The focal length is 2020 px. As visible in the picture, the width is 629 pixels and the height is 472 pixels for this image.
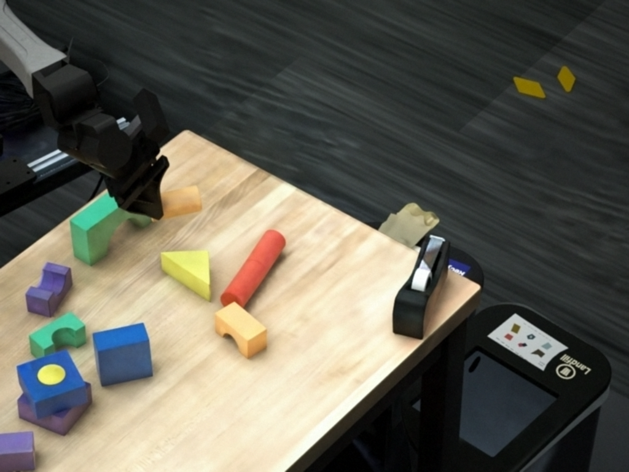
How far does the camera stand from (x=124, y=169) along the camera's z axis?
290.5 centimetres

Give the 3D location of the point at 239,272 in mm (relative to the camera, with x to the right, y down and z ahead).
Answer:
(-113, 55, 3018)

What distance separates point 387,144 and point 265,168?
303 mm

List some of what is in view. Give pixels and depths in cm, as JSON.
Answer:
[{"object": "yellow triangular block", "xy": [195, 279], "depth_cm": 301.3}, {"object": "yellow cylinder", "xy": [51, 373], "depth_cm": 281.0}, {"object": "purple arch block", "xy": [53, 296], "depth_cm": 298.4}, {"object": "green arch block", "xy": [55, 334], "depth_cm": 292.8}, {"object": "light orange arch block", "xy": [247, 343], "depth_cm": 291.0}]

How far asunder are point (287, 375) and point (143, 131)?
41.1cm

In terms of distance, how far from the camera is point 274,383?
2.897 meters

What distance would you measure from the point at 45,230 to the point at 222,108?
582 millimetres

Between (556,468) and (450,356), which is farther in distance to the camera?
(556,468)

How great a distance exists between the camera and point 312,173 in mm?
4732

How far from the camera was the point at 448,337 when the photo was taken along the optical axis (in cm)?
306.4

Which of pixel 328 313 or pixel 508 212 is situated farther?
pixel 508 212

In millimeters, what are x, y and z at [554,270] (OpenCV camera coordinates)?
(533, 77, 4486)

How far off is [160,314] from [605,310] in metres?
1.639

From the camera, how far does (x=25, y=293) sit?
303.5 cm

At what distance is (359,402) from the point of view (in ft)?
9.419

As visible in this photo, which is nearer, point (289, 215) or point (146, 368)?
point (146, 368)

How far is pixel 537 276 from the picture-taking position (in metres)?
4.472

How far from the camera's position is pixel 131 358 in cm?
287.0
